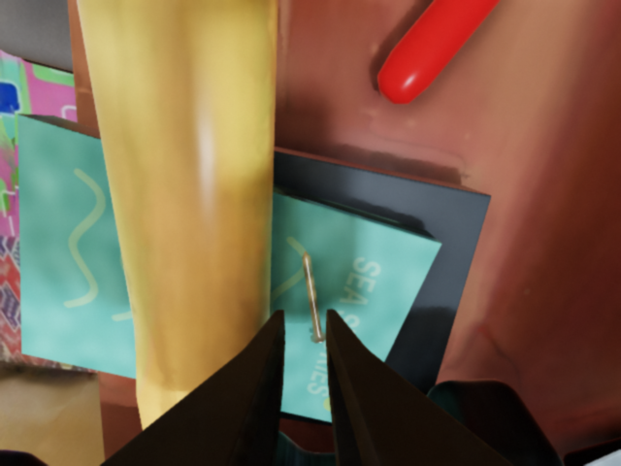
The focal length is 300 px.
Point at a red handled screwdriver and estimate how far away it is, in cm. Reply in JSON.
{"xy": [452, 25], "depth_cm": 12.7}
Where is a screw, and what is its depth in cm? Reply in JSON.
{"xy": [309, 276], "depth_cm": 13.1}
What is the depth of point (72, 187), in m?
0.122
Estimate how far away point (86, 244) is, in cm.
13.0
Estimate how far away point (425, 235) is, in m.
0.136
